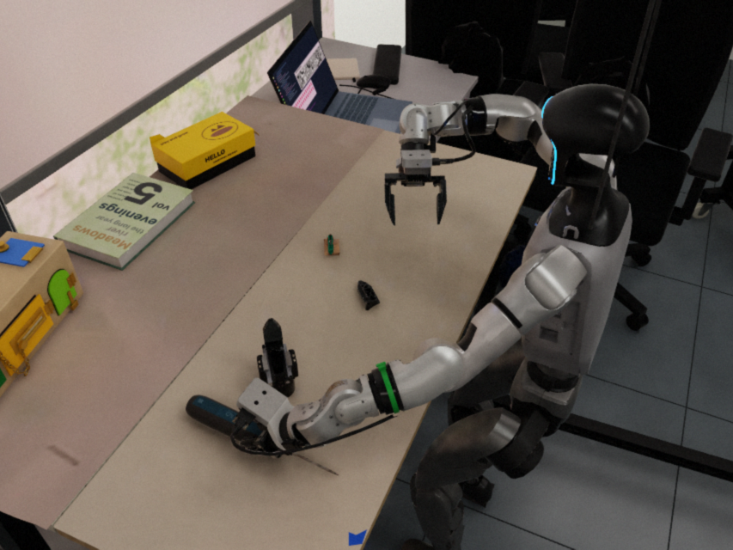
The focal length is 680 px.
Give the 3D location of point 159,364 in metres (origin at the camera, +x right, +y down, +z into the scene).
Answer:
(-0.358, 0.155, 1.184)

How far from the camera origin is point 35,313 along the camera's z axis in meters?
1.172

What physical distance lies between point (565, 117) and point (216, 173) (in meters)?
0.937

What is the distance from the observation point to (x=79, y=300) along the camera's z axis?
51.14 inches

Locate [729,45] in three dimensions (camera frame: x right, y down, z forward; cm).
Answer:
(106.4, -67.2, 194.7)

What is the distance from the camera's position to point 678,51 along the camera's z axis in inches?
82.79

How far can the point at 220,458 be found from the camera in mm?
1049

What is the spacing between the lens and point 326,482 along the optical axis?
101.8 cm

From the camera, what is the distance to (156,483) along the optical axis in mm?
1018

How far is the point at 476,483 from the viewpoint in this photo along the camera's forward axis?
182.4 centimetres

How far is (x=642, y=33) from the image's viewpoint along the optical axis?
0.730m

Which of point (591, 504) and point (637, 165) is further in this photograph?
point (637, 165)

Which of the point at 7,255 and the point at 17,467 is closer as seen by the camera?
the point at 17,467

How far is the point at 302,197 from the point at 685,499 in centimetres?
134.7

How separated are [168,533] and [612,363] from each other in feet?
5.455

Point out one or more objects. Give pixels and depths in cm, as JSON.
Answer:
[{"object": "wooden toy lock box", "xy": [7, 314], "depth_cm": 111.4}, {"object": "electric screwdriver", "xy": [203, 409], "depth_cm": 106.6}]

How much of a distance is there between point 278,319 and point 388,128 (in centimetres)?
94.3
